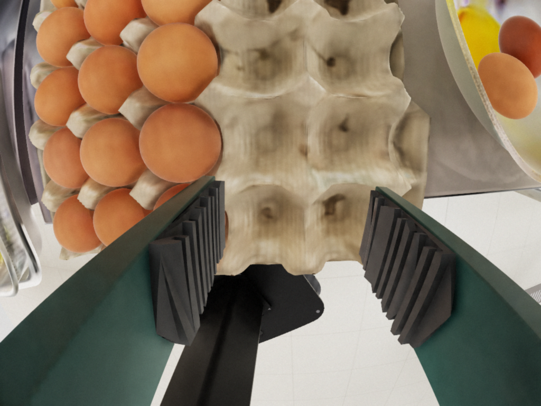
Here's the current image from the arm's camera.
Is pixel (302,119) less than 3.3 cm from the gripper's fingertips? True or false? false
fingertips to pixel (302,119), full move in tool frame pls right 0.8 cm, up 3.0 cm, forward 7.0 cm
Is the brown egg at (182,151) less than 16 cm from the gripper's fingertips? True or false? true
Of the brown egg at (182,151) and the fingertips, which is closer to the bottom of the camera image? the fingertips
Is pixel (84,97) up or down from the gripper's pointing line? up
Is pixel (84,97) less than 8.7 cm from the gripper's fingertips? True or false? false
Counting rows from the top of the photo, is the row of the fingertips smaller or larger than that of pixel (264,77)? larger
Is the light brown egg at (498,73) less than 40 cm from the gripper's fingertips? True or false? true
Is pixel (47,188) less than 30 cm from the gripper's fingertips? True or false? true
